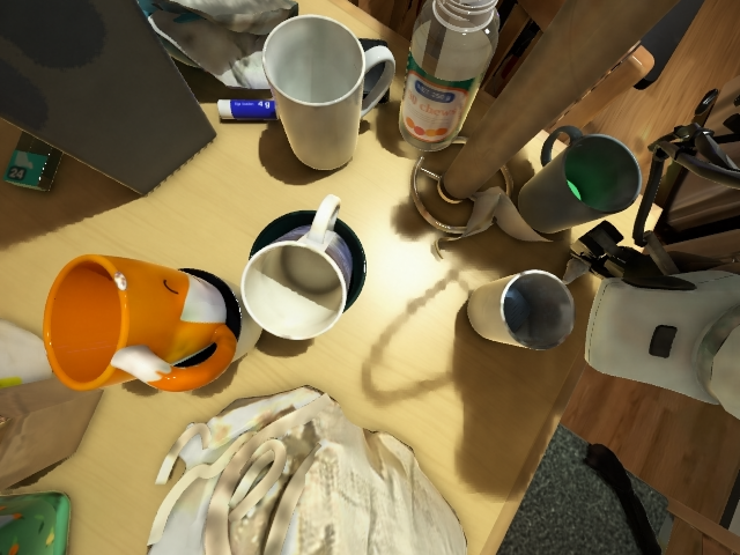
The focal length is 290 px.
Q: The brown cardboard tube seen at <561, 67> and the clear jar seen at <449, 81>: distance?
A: 4.7 inches
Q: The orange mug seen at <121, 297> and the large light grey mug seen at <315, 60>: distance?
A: 11.1 inches
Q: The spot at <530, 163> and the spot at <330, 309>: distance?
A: 13.5 inches
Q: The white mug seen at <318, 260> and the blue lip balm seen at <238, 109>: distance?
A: 8.7 inches
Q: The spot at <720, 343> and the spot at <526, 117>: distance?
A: 7.2 inches
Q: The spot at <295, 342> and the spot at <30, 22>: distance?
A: 12.0 inches
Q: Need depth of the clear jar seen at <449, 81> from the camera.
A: 10.8 inches
